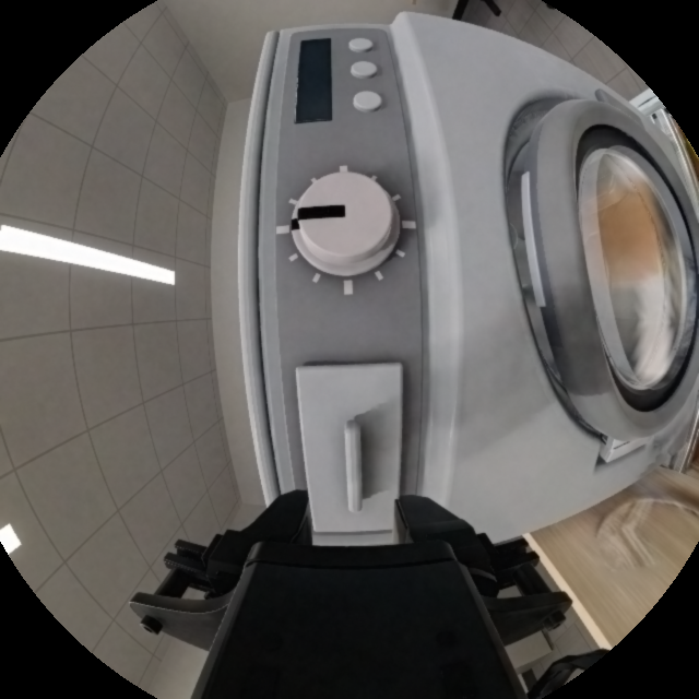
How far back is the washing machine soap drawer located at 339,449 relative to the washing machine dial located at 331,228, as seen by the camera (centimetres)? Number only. 2.7
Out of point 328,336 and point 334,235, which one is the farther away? point 328,336
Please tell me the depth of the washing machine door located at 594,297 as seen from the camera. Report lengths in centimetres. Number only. 10.4
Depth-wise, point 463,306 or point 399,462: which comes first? point 463,306
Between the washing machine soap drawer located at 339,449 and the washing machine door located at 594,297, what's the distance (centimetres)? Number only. 15.8
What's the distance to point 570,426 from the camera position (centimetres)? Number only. 11.7
